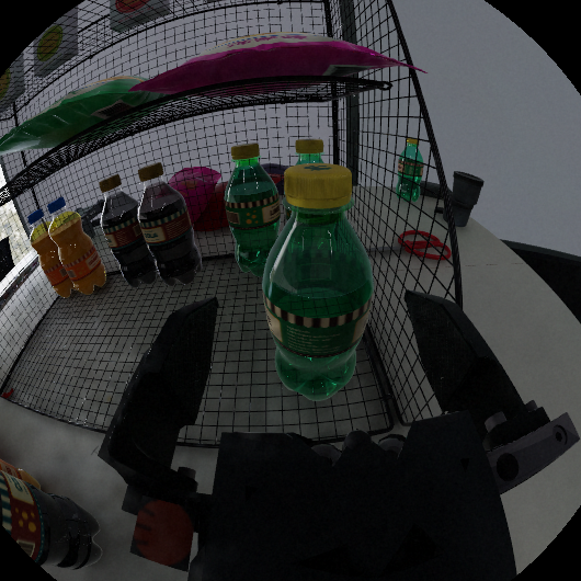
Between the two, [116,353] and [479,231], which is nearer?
[116,353]

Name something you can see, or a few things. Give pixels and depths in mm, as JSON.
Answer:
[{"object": "green soda bottle", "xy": [304, 322], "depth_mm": 114}, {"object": "cola bottle", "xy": [173, 227], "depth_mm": 250}, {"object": "orange juice bottle", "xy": [86, 265], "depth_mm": 280}, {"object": "black wire rack", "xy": [253, 80], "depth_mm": 93}]

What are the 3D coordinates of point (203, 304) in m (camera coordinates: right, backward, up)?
(-0.033, -0.091, -0.005)

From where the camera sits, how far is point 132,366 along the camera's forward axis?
20.9cm

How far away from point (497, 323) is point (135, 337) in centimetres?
42.2

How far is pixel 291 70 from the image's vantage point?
10.2 centimetres

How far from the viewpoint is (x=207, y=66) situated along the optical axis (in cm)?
8.3

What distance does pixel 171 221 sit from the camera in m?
0.245

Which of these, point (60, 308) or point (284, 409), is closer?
point (284, 409)

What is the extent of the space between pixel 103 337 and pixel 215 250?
211mm

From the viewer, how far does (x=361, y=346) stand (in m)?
0.219

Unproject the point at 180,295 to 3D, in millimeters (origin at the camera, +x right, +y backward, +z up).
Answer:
(-139, -293, -5)

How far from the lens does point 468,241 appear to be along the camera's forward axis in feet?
1.220

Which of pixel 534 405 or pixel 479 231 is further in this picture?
pixel 479 231

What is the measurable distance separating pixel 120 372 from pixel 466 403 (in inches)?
10.77

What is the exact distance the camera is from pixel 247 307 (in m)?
0.269

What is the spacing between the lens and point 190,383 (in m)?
0.071

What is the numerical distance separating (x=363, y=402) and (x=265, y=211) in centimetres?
20.3
